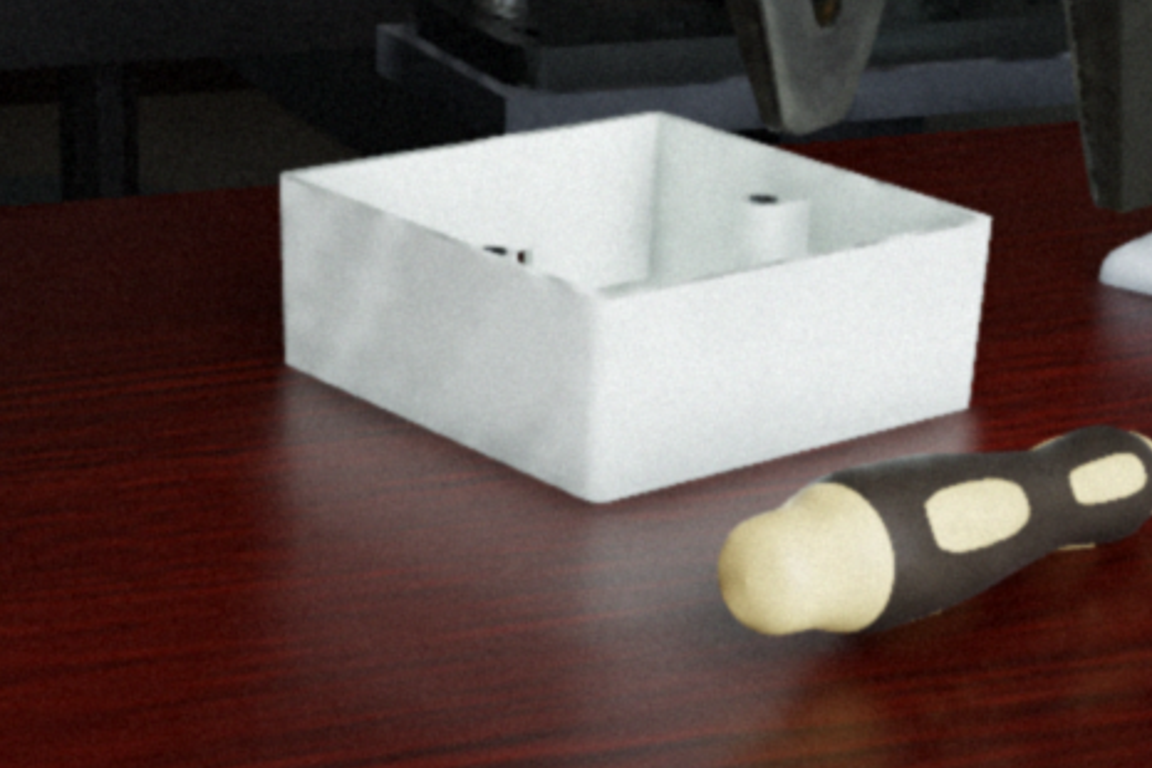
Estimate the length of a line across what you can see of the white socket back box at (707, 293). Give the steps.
True size ~ 12.3 cm
Opposite edges: (284, 363), (988, 247)
Size in pixels = sqrt((988 - 284)**2 + (363 - 247)**2) = 713 px
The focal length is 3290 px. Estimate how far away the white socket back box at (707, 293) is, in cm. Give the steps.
Depth = focal length * true size / size in pixels = 3290 * 12.3 / 713 = 56.8 cm
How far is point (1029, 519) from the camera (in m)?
0.482
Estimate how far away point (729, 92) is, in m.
0.790
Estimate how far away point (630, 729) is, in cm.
43.9
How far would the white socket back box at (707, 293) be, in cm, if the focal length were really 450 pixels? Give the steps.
Depth = focal length * true size / size in pixels = 450 * 12.3 / 713 = 7.8 cm
